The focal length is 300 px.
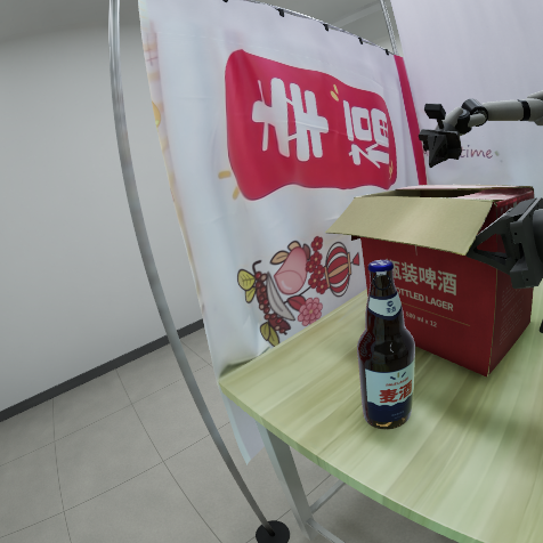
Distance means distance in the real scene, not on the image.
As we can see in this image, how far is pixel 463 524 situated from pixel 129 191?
0.624 meters

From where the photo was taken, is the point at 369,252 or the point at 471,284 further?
the point at 369,252

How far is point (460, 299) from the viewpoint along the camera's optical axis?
38.4 cm

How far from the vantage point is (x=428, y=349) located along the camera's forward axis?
0.472 m

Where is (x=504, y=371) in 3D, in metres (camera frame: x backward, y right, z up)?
(-0.359, 0.365, -0.159)

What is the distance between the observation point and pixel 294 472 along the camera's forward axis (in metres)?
0.612

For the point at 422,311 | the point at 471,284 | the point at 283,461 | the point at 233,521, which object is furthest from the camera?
the point at 233,521

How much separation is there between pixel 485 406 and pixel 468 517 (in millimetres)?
176

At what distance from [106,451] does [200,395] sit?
4.066 feet

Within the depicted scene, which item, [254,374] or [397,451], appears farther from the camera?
[254,374]

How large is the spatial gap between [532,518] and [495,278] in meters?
0.301

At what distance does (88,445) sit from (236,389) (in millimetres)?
1485

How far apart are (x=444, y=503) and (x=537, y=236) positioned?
285 millimetres

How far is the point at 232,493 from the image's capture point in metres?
0.975

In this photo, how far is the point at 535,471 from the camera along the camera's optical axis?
0.189m

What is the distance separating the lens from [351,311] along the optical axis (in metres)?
0.695

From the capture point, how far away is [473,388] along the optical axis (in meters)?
0.354

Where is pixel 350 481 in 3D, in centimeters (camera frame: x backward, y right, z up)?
(-28.9, 8.8, -25.0)

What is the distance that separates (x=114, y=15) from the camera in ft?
1.165

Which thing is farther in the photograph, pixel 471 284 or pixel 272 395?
pixel 272 395

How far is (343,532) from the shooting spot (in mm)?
723

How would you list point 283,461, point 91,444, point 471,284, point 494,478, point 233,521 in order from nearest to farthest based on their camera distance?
point 494,478, point 471,284, point 283,461, point 233,521, point 91,444

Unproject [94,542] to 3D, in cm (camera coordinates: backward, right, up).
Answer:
(-72.2, -75.7, -106.8)
